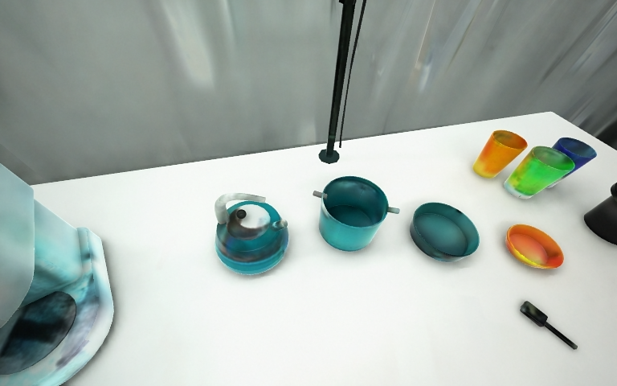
[request] From the camera, how far is the orange dish @ (520, 240), in meters? Round it. Just the number.
[reply] 0.43
[request] From the camera, how far is the teal pot @ (366, 205), in meters? Round it. Just the number.
[reply] 0.44
[request] From the camera, how far is the teal pan @ (454, 232), in meters? Round it. Just the number.
[reply] 0.43
[request] From the camera, how far is the teal kettle @ (271, 248), in meters? Round it. Just the number.
[reply] 0.35
[request] From the camera, how far is the green cup @ (548, 168), in meters? Round it. Just the number.
[reply] 0.43
[request] From the camera, how far is the spot at (15, 18), in meters? Round it. Just the number.
[reply] 0.62
[request] Which is nearer to the camera, would you say: the orange cup @ (510, 145) or the spot at (514, 308)?
[reply] spot at (514, 308)
